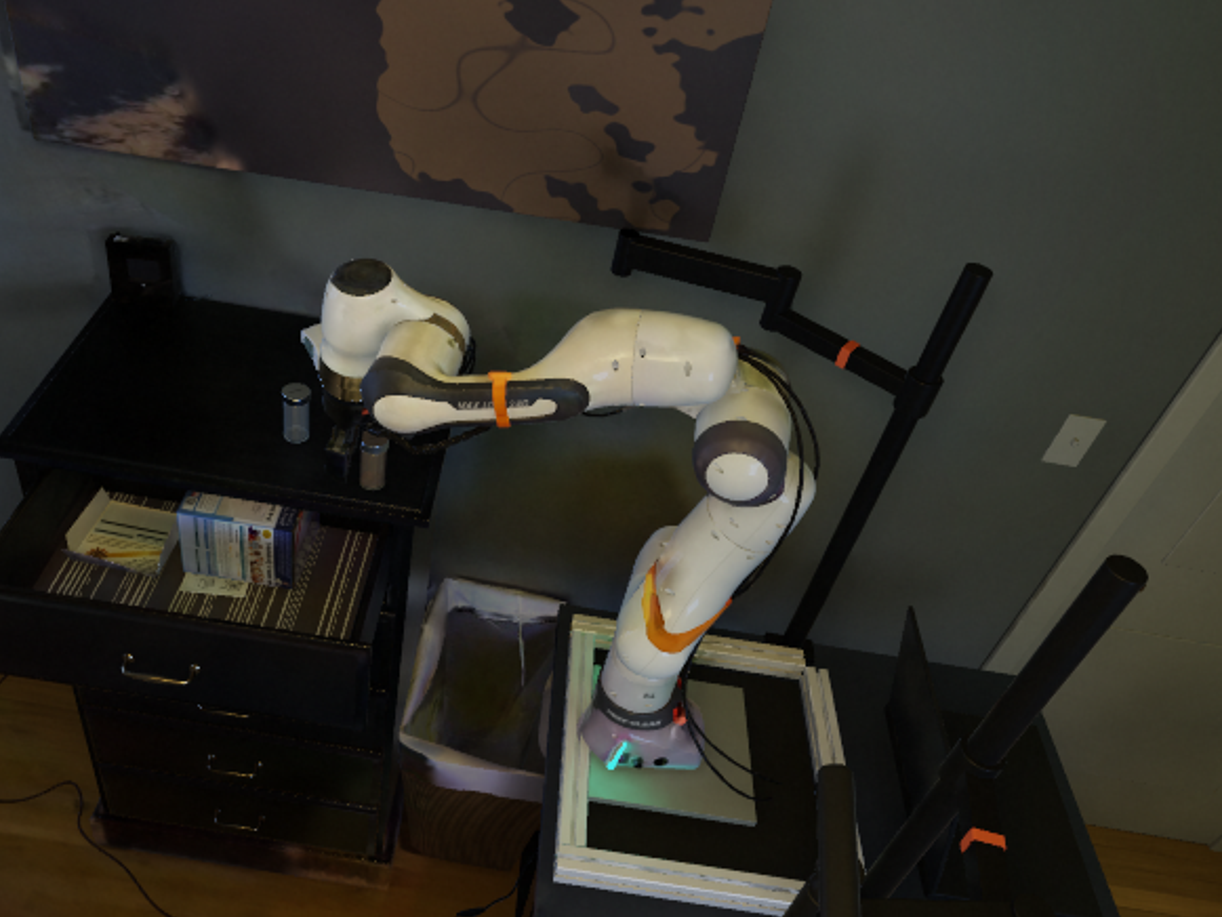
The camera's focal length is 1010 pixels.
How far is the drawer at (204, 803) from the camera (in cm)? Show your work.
Physical size ≈ 59.4 cm
Opposite edges: (103, 787), (376, 831)
Size in the image = √((376 - 103)² + (831 - 787)²) = 277 px
Depth = focal length × physical size / size in the image = 1010 × 59.4 / 277 = 216.6 cm
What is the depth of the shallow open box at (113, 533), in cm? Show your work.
Physical size ≈ 17.0 cm
Opposite edges: (75, 520), (169, 552)
Size in the image = √((169 - 75)² + (552 - 520)²) = 99 px
Depth = focal length × physical size / size in the image = 1010 × 17.0 / 99 = 173.4 cm
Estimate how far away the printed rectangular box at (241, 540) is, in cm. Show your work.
Physical size ≈ 20.8 cm
Opposite edges: (179, 530), (308, 551)
Size in the image = √((308 - 179)² + (551 - 530)²) = 131 px
Depth = focal length × physical size / size in the image = 1010 × 20.8 / 131 = 160.4 cm
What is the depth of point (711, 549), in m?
1.265
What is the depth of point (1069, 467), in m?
1.962
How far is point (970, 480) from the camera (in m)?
2.006
